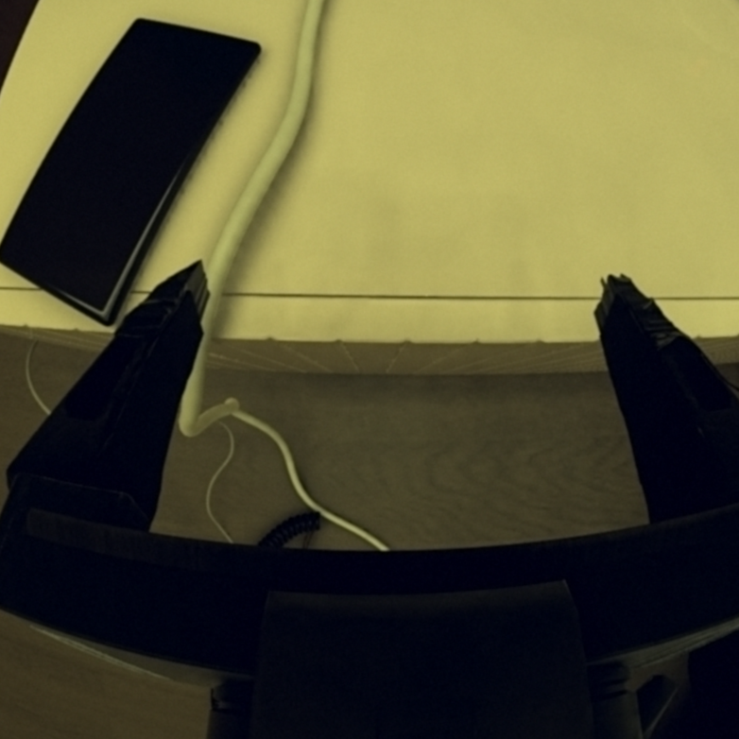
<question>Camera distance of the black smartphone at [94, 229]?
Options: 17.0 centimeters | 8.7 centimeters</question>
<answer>17.0 centimeters</answer>
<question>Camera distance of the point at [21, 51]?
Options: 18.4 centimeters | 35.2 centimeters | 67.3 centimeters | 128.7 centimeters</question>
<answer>18.4 centimeters</answer>
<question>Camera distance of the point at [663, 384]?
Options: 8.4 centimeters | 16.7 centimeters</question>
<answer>8.4 centimeters</answer>
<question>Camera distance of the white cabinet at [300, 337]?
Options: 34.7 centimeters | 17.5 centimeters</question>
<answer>17.5 centimeters</answer>
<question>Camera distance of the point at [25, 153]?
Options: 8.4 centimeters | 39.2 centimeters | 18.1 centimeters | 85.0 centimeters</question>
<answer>18.1 centimeters</answer>
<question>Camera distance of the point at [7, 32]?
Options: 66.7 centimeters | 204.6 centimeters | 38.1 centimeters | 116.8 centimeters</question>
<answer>38.1 centimeters</answer>
